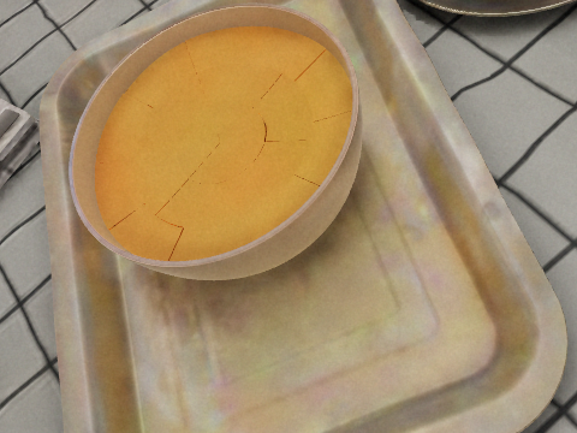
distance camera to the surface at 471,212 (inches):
9.2
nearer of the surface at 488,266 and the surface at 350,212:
surface at 488,266
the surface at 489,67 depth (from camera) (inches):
11.0
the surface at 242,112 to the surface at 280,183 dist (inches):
1.6
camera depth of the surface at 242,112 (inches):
9.9
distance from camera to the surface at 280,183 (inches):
8.9
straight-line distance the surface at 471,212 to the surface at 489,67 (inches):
3.2
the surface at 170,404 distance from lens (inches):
9.9
